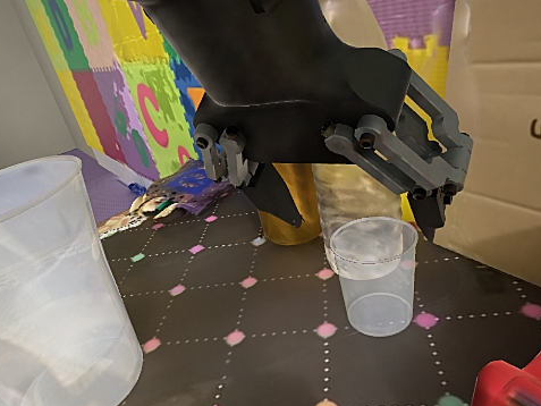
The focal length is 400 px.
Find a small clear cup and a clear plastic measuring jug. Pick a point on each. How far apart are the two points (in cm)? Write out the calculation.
Small clear cup: at (361, 252), depth ~ 30.4 cm
Clear plastic measuring jug: at (35, 301), depth ~ 21.4 cm
Gap across the image ~ 19.5 cm
Depth gap = 30.4 - 21.4 = 9.0 cm
Straight-line distance = sqrt(gap across the image**2 + depth gap**2) = sqrt(19.5**2 + 9.0**2) = 21.5 cm
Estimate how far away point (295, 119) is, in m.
0.154
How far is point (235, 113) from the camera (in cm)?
16.4
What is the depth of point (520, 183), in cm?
28.6
